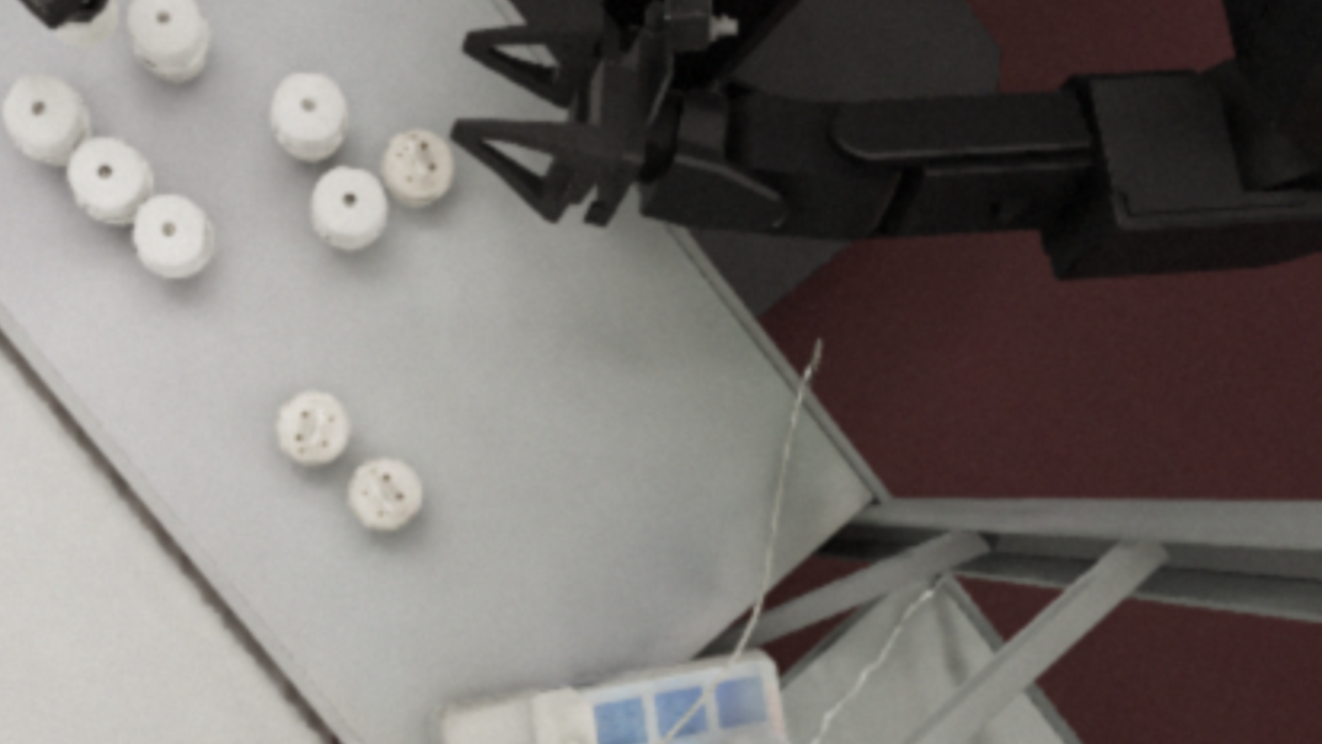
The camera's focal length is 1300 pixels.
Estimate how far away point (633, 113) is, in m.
0.719
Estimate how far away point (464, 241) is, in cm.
90.2
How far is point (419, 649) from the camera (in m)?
0.895
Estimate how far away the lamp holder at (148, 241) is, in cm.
80.9
